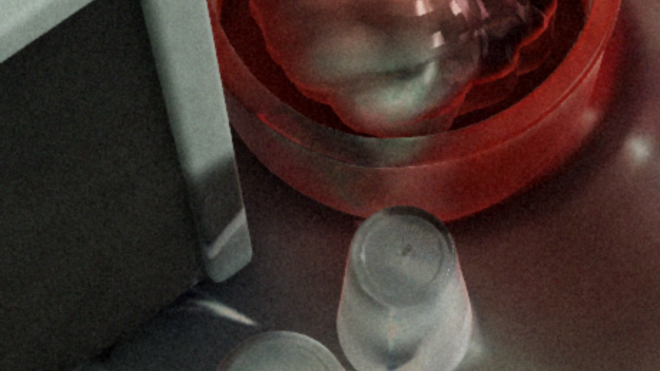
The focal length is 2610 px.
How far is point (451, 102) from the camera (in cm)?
89.7
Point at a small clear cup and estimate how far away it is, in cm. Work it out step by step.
Pixel: (380, 307)
Endpoints: (340, 297), (468, 297)
Size in the image = 468 - 340 = 128 px
Physical size ≈ 4.4 cm
Depth = focal length · physical size / size in the image = 2610 · 4.4 / 128 = 89.7 cm
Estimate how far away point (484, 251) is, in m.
0.946
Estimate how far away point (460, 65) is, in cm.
88.5
